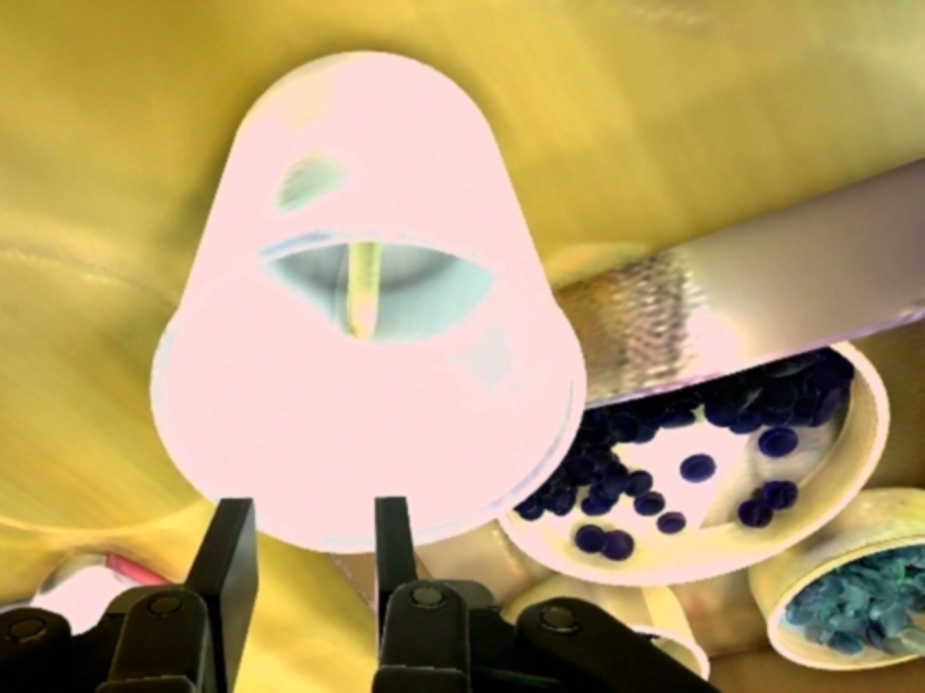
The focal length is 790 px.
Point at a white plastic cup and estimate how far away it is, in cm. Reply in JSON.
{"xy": [429, 429], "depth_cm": 27.6}
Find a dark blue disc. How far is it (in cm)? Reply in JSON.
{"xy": [771, 447], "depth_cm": 39.4}
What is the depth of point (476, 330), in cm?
29.4
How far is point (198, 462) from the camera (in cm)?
22.8
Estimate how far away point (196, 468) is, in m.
0.226
